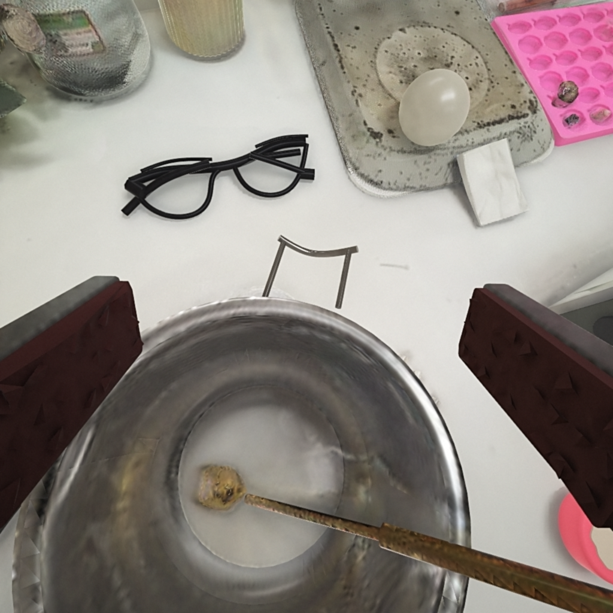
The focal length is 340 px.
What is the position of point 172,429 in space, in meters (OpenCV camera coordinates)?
(-0.056, 0.052, 0.141)

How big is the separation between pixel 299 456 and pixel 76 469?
0.262ft

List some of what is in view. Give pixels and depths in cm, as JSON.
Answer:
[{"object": "off-white ball", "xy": [432, 112], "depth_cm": 21.9}, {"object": "golden-brown spoon", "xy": [597, 597], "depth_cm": 7.6}, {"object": "black glasses", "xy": [269, 164], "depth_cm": 25.3}, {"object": "artificial flower bouquet", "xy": [23, 39], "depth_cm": 20.2}, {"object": "white rectangular packet", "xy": [481, 167], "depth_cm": 25.8}]

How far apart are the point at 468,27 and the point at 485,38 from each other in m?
0.018

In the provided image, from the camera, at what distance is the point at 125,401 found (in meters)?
0.113

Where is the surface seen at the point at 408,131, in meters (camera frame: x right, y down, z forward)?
(0.072, -0.124, 0.238)

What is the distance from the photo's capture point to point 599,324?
8.54 inches

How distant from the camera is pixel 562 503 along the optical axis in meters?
0.214

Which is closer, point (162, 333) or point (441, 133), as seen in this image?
point (162, 333)

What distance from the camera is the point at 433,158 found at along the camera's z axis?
0.845 feet

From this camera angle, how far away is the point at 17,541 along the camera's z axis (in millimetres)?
86

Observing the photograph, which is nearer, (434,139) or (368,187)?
(434,139)

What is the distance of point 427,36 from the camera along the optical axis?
0.286 m

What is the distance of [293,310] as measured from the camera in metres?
0.110

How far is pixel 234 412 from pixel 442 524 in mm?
88

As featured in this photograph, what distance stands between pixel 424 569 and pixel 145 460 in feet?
0.345

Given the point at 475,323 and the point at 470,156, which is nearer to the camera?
the point at 475,323

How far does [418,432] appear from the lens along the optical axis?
0.359 feet
